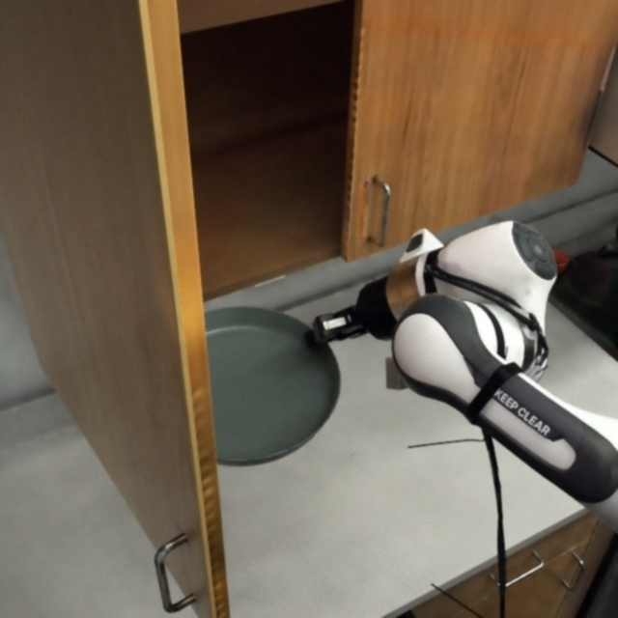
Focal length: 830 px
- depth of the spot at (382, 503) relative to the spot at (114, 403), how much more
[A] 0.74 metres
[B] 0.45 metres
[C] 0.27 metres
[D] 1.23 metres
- [A]
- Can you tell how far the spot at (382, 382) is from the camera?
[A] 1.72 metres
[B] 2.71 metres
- [A]
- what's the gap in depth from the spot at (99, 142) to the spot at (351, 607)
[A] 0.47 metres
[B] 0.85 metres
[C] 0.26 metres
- [B]
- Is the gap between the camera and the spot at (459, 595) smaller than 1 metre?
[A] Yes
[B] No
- [B]
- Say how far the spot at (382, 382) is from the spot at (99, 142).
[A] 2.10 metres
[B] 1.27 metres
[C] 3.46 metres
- [B]
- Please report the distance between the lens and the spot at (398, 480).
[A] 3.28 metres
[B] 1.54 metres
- [B]
